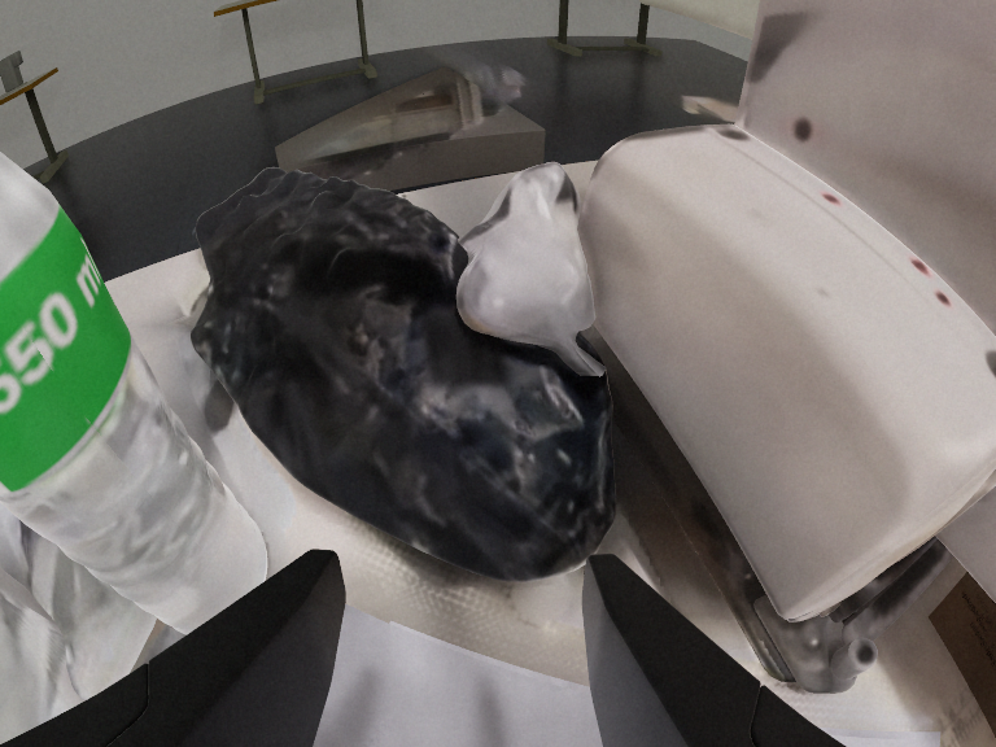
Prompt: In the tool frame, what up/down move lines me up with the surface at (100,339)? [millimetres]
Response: up by 31

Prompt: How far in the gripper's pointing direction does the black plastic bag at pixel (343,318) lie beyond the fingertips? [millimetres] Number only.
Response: 143

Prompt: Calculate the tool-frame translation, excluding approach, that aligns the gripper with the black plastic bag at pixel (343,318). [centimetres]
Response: left by 5.9, up by 1.1

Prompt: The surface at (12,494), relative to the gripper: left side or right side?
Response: left

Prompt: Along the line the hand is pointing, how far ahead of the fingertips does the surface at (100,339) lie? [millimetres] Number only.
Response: 36

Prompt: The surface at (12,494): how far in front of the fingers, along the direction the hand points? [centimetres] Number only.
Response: 0.9

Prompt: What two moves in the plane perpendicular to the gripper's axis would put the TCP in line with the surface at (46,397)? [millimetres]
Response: left by 94, up by 23

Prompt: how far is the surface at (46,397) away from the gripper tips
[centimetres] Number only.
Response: 9.8

